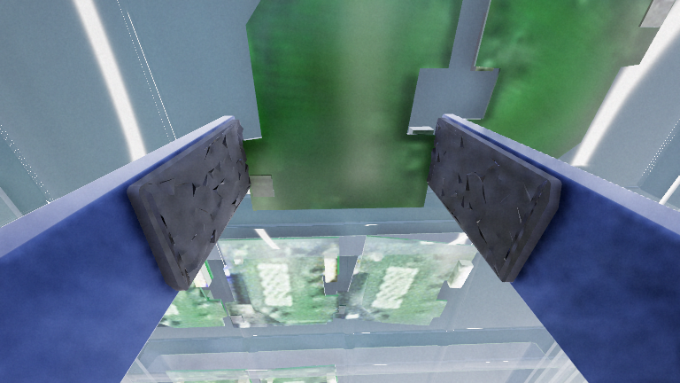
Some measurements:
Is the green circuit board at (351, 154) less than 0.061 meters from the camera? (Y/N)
N
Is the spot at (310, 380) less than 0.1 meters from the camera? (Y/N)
N
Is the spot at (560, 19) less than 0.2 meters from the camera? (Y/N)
Y
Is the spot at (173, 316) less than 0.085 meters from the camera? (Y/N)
N
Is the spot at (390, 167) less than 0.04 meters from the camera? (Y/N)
N
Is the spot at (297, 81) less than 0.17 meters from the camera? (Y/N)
Y
